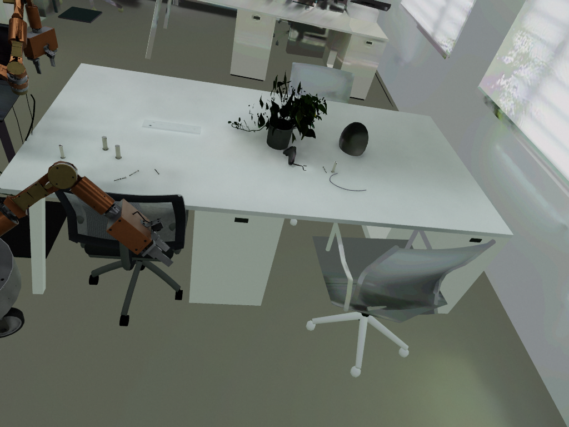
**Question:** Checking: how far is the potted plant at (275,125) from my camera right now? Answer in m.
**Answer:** 1.92 m.

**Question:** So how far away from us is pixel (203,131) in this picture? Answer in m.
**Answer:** 2.07 m.

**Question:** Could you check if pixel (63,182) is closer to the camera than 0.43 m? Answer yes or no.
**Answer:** No.

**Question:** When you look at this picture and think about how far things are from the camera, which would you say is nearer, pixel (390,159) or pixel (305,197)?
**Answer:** Pixel (305,197).

